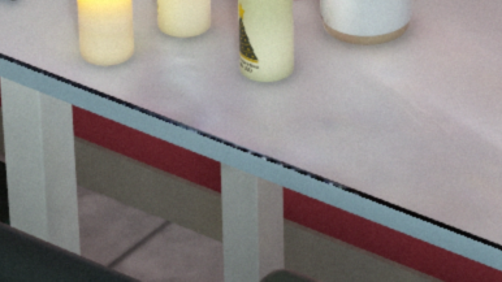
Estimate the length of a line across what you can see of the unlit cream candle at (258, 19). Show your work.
Actual size: about 5.2 cm
Opposite edges: (237, 19), (292, 19)
Apparent size = 292 - 237 = 55 px
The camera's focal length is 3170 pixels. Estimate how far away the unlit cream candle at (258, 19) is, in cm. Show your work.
Distance = focal length * actual size / apparent size = 3170 * 5.2 / 55 = 299.7 cm
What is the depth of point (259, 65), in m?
3.02
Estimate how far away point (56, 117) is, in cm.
340.7
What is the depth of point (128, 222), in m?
4.29
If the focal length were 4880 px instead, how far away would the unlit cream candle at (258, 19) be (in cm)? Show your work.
Distance = focal length * actual size / apparent size = 4880 * 5.2 / 55 = 461.4 cm
